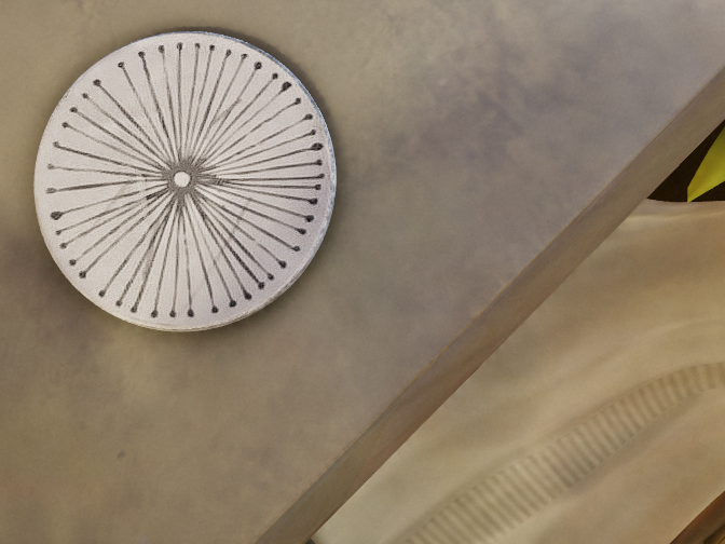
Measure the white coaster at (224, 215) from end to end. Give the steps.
True span ~ 10.4 cm
Endpoints: (77, 289), (293, 73)
Span in the image = sqrt((293 - 77)**2 + (289 - 73)**2) = 305 px
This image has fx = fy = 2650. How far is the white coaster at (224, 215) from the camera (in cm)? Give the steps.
Distance from the camera = focal length * true span / span in the image = 2650 * 10.4 / 305 = 90.4 cm
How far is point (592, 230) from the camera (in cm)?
95.0
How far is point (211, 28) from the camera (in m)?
0.92
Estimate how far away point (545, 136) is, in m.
0.91
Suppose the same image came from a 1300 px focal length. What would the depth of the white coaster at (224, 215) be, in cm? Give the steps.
Distance from the camera = focal length * true span / span in the image = 1300 * 10.4 / 305 = 44.3 cm
